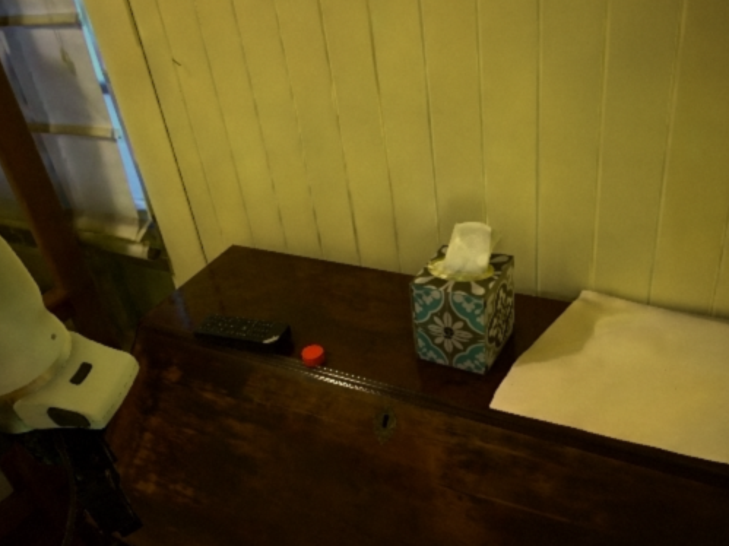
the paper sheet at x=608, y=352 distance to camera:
90.8 cm.
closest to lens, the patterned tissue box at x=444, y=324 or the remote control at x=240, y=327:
The patterned tissue box.
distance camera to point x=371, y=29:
97.3 cm.
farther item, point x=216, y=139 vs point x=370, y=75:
Point x=216, y=139.
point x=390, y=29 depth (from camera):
95.5 cm.
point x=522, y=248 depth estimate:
104.2 cm.
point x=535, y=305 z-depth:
102.7 cm.
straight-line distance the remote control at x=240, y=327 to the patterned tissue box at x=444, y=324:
34.6 cm.
